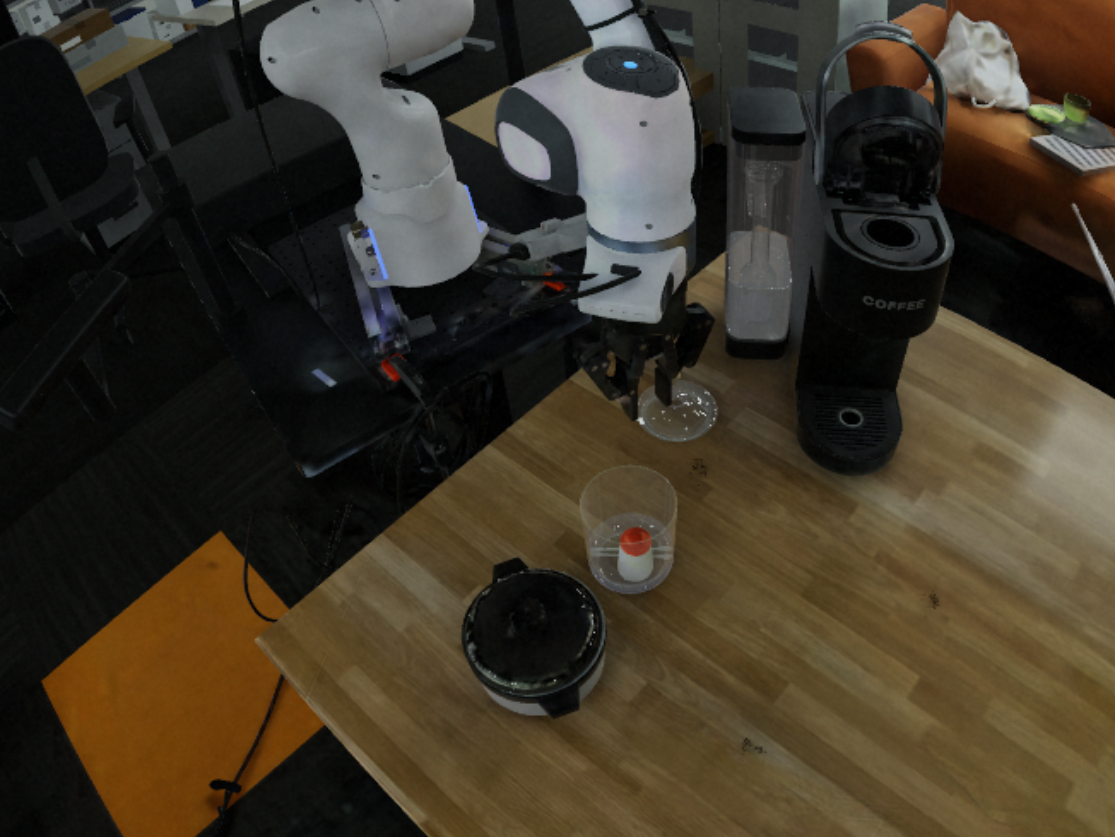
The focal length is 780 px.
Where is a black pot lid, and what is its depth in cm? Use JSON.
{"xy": [508, 622], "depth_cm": 66.4}
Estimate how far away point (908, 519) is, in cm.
73.7
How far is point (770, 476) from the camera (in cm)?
80.3
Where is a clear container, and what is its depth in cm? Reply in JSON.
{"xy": [630, 485], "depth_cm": 74.3}
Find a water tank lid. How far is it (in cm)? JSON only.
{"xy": [782, 127], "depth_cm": 68.6}
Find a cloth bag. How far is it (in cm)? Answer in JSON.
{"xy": [965, 84], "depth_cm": 186.0}
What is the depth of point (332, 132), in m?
1.32
